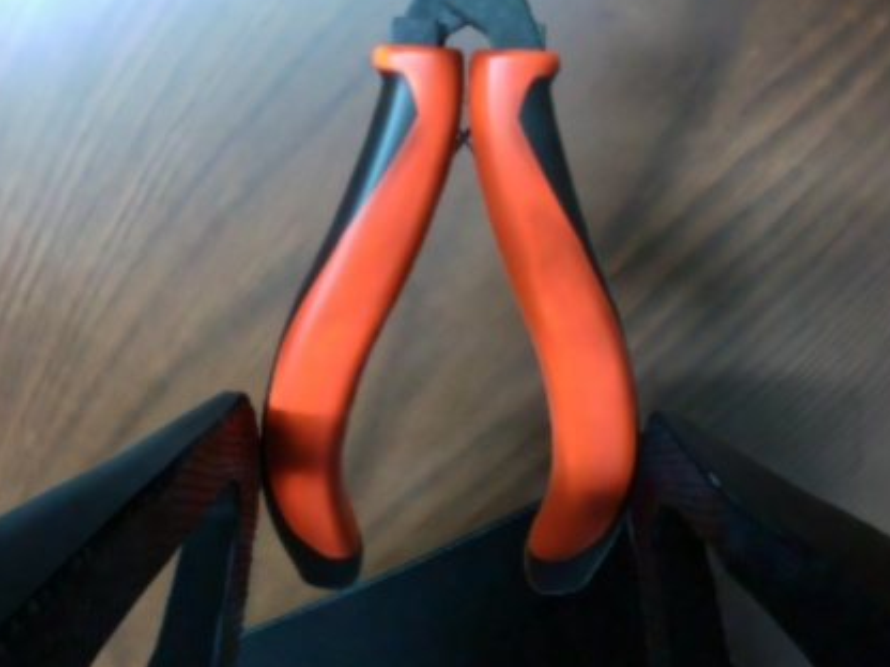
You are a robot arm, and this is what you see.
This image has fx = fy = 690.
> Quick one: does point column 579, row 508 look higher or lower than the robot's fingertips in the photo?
Lower
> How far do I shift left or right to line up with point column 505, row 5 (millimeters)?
Right: 5 millimetres
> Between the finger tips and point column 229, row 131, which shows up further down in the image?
The finger tips
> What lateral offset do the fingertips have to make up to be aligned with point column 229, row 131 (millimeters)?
Left: 51 millimetres
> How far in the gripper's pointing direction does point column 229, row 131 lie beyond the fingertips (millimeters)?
Approx. 85 millimetres
